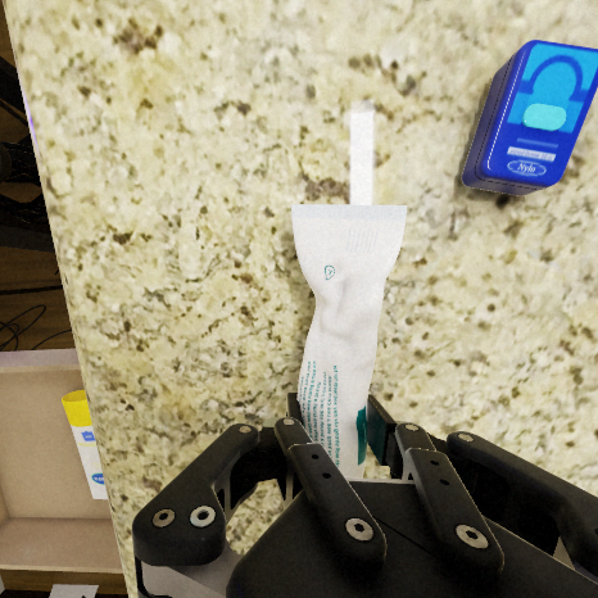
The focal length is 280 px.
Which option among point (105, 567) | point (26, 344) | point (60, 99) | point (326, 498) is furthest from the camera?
point (26, 344)

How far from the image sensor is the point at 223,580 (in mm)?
51

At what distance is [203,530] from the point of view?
5.6 centimetres

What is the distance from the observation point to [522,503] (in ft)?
0.296

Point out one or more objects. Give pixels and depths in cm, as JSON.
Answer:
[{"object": "blue dental floss box", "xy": [516, 125], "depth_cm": 16.0}]

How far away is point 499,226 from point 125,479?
0.299m

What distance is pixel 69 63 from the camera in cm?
16.2

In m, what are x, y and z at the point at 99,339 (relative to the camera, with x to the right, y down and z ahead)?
(-0.138, 0.030, 0.168)

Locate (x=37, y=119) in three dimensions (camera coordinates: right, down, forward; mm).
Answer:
(-157, -102, 162)

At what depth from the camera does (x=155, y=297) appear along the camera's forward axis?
0.170 metres

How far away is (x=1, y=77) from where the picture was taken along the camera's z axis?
691 mm

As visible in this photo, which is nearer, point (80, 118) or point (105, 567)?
point (80, 118)

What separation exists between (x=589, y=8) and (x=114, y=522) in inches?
16.70

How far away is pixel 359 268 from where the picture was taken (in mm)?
130

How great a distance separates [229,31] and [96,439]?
27.0 cm

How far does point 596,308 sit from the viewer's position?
7.35 inches

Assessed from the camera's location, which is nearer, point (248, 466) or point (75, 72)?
point (248, 466)

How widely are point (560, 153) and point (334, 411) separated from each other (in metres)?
0.161
